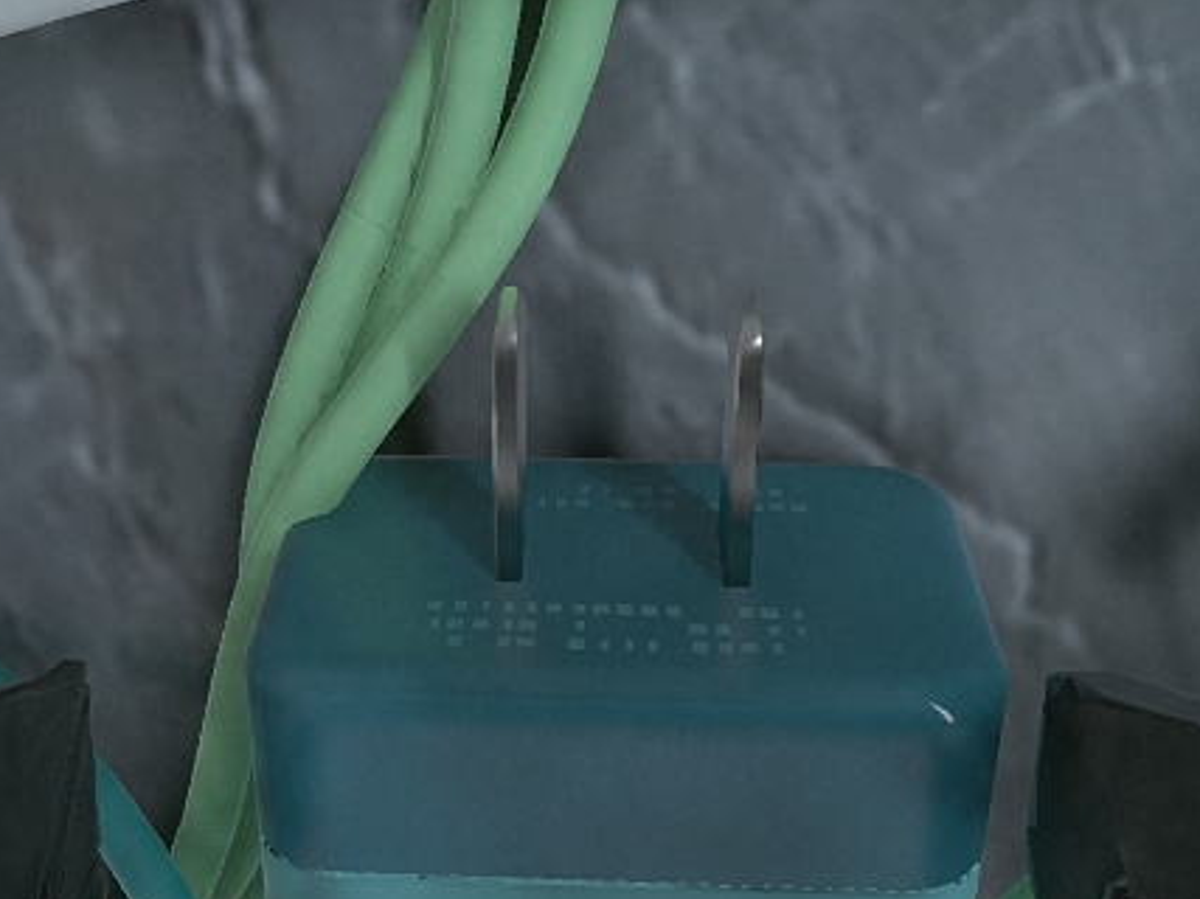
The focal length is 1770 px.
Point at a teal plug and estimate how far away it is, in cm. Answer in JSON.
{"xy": [560, 804], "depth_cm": 9.3}
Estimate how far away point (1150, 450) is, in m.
0.11
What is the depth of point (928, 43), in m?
0.10
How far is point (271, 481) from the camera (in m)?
0.11
